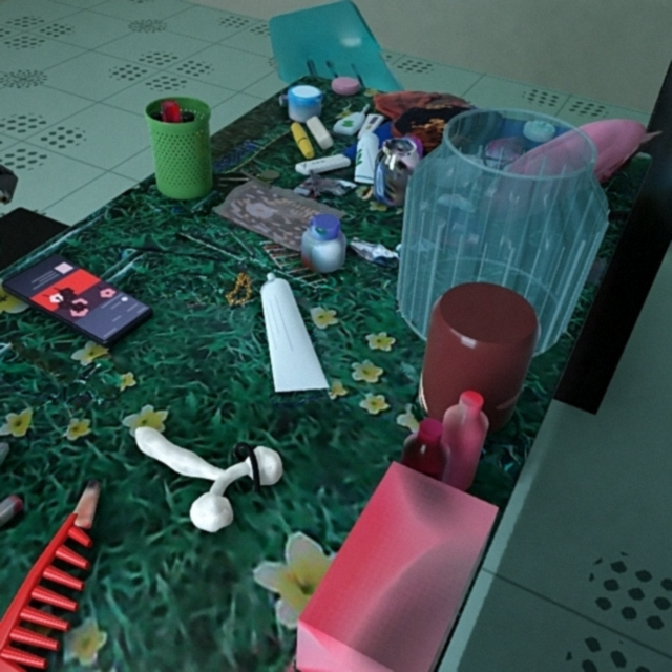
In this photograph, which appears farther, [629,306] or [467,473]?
[629,306]

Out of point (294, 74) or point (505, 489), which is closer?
point (505, 489)

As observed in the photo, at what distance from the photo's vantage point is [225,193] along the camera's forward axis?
3.183ft

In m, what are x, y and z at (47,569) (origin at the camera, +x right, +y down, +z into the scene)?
(-0.215, 0.174, 0.537)

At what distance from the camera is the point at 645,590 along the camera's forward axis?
1.380 m

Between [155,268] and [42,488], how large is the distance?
31.6 cm

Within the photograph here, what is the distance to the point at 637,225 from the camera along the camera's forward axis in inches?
55.20

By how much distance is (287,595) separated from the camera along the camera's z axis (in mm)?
541

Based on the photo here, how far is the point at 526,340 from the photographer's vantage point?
0.603 m

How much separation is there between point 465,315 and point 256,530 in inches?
9.88

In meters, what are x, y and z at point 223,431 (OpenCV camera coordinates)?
(-0.103, 0.087, 0.659)

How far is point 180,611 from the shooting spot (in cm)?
52.8

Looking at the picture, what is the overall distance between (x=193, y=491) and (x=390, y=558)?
19.6 centimetres

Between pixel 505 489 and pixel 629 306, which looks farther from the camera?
pixel 629 306

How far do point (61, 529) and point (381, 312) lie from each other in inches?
15.63

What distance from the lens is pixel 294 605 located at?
536 mm

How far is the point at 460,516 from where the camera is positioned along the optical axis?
51.9 cm
